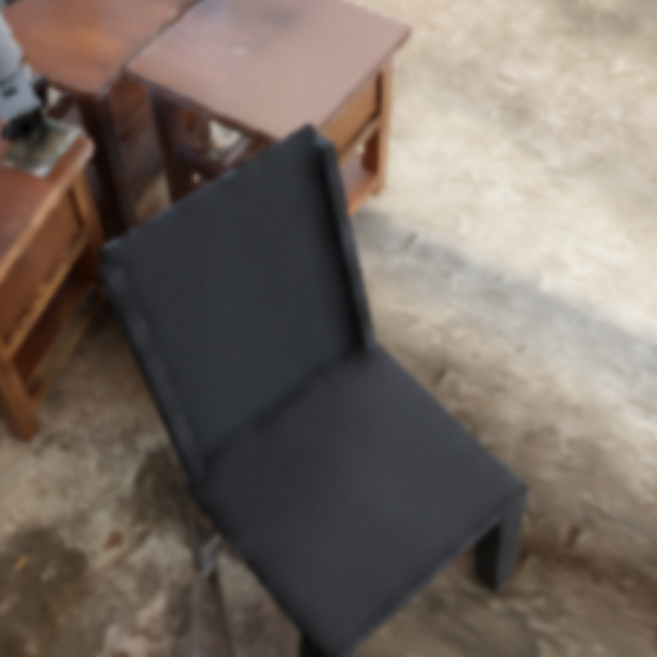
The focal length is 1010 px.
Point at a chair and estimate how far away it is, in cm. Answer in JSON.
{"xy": [357, 525], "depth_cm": 141.8}
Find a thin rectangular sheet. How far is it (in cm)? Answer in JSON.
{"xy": [41, 151], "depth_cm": 176.3}
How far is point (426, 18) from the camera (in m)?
2.723
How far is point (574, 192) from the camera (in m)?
2.348
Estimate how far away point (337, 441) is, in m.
1.497
